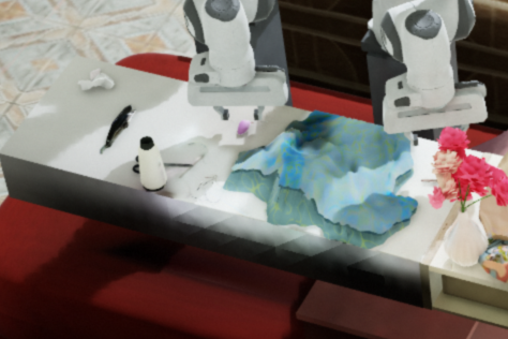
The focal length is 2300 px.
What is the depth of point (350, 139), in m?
4.60
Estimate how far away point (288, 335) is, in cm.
487.0
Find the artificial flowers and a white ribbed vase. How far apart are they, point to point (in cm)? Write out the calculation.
Artificial flowers: at (454, 160), depth ≈ 423.9 cm
White ribbed vase: at (467, 240), depth ≈ 428.1 cm
Offset in the image plane ≈ 15.1 cm
Depth offset = 428.1 - 423.9 = 4.2 cm
Total distance = sqrt(offset in the image plane^2 + depth offset^2) = sqrt(15.1^2 + 4.2^2) = 15.7 cm
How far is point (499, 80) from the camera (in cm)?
529.7
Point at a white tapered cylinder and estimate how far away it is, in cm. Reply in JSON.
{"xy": [149, 177], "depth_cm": 453.8}
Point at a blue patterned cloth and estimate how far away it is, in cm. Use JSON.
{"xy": [356, 206], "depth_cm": 444.6}
